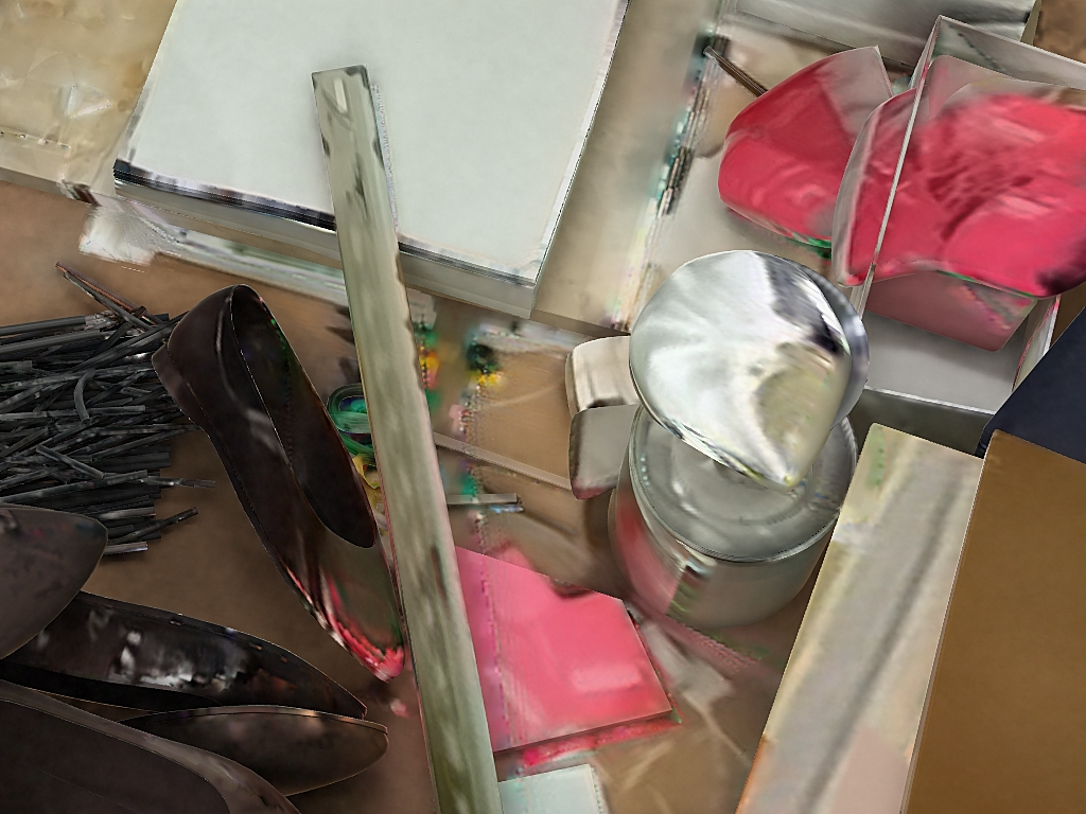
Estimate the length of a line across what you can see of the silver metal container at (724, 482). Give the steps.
True span ≈ 12.8 cm
Opposite edges: (632, 427), (858, 455)
Span in the image = sqrt((858 - 632)^2 + (455 - 427)^2) = 228 px
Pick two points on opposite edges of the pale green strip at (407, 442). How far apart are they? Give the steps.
True span ≈ 3.5 cm
Opposite edges: (373, 449), (433, 438)
Span in the image = sqrt((433 - 373)^2 + (449 - 438)^2) = 61 px
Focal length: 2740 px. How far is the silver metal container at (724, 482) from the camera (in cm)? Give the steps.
Depth = focal length * true span / span in the image = 2740 * 12.8 / 228 = 153.8 cm
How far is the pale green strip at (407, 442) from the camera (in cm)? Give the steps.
Depth = focal length * true span / span in the image = 2740 * 3.5 / 61 = 157.2 cm
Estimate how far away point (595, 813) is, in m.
1.53
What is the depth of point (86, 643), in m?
1.46
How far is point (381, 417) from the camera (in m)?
1.56
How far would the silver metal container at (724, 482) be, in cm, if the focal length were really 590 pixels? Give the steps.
Depth = focal length * true span / span in the image = 590 * 12.8 / 228 = 33.1 cm
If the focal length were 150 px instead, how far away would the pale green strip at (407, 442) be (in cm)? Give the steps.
Depth = focal length * true span / span in the image = 150 * 3.5 / 61 = 8.6 cm
